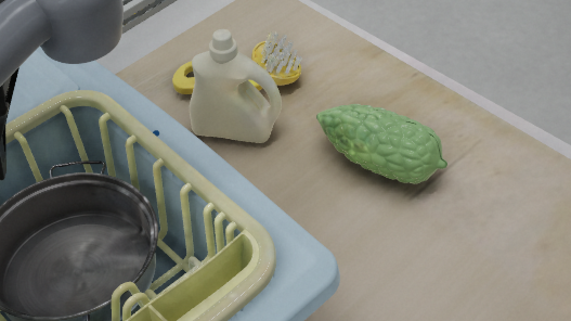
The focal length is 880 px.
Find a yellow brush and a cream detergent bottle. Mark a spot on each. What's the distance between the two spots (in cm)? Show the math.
Yellow brush: pixel (273, 62), depth ≈ 63.4 cm
Cream detergent bottle: pixel (238, 111), depth ≈ 59.4 cm
Offset across the image ≈ 4.2 cm
Depth offset = 63.4 − 59.4 = 4.0 cm
Straight-line distance = √(offset across the image² + depth offset²) = √(4.2² + 4.0²) = 5.8 cm
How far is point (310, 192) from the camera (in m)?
0.587
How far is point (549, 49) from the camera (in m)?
1.812
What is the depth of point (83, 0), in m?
0.278
